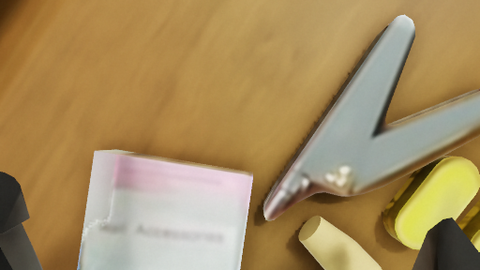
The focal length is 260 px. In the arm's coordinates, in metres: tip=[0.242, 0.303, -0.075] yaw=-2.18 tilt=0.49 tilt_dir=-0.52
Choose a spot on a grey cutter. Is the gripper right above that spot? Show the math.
Grey cutter: pixel (392, 152)
Spot straight below the gripper: (239, 199)
Error right in the image ≈ 0.068 m
Error up in the image ≈ 0.019 m
Image right, in the arm's axes = (cos(yaw), sin(yaw)) = (cos(-2.18), sin(-2.18)) = (-0.572, -0.820)
Image up, in the arm's axes = (-sin(yaw), cos(yaw)) = (0.820, -0.572)
Move = error right × image right + error up × image up = 0.068 × (-0.572, -0.820) + 0.019 × (0.820, -0.572) = (-0.023, -0.067) m
Goal = tip + move = (0.242, 0.303) + (-0.023, -0.067) = (0.219, 0.236) m
Distance to move = √((-0.023)² + (-0.067)²) = 0.071 m
Lined up (within 0.02 m)? 0.071 ≥ 0.02, so no
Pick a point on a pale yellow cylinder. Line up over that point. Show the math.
Pale yellow cylinder: pixel (322, 233)
Spot straight below the gripper: (239, 199)
Error right in the image ≈ 0.036 m
Error up in the image ≈ -0.015 m
Image right, in the arm's axes = (cos(yaw), sin(yaw)) = (cos(-2.18), sin(-2.18)) = (-0.572, -0.820)
Image up, in the arm's axes = (-sin(yaw), cos(yaw)) = (0.820, -0.572)
Move = error right × image right + error up × image up = 0.036 × (-0.572, -0.820) + (-0.015) × (0.820, -0.572) = (-0.033, -0.021) m
Goal = tip + move = (0.242, 0.303) + (-0.033, -0.021) = (0.209, 0.282) m
Distance to move = √((-0.033)² + (-0.021)²) = 0.039 m
Lined up already (within 0.02 m)? 0.039 ≥ 0.02, so no
